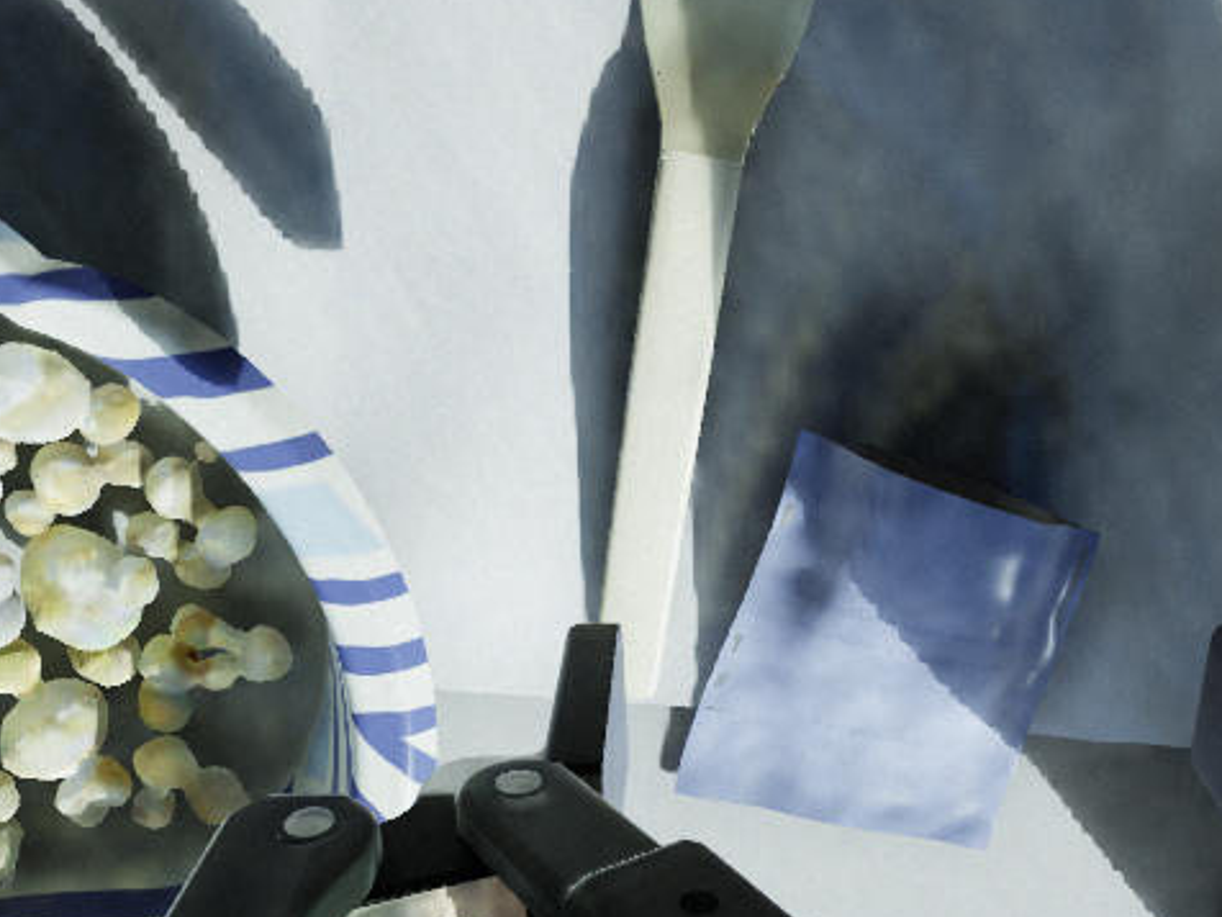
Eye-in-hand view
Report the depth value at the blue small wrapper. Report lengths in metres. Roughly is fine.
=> 0.18 m
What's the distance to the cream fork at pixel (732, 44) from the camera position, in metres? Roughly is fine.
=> 0.17 m
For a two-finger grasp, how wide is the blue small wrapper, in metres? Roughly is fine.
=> 0.05 m
